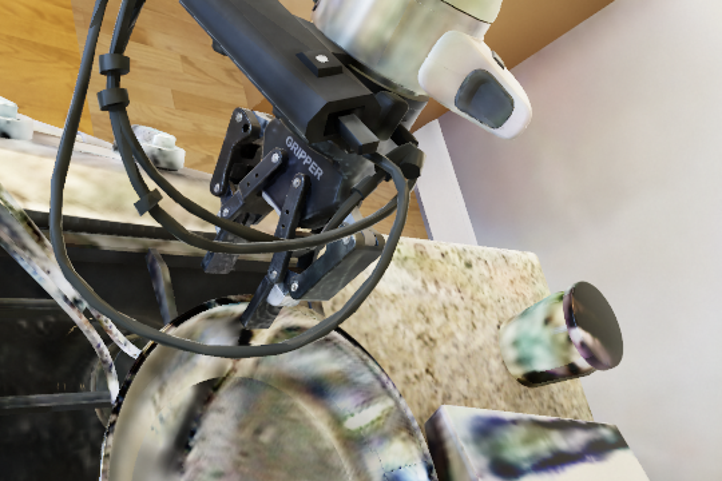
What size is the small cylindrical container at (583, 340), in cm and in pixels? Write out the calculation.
True span ≈ 12.1 cm
Opposite edges: (507, 368), (615, 315)
Apparent span = sqrt((615 - 507)^2 + (368 - 315)^2) = 120 px
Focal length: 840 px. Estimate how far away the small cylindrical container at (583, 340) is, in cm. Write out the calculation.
Distance from the camera = focal length * true span / apparent span = 840 * 12.1 / 120 = 84.7 cm
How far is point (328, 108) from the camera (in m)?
0.365
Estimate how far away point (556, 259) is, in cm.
220.4
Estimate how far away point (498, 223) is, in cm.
234.3
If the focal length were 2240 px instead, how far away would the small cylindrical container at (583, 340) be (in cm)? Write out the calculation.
Distance from the camera = focal length * true span / apparent span = 2240 * 12.1 / 120 = 225.9 cm
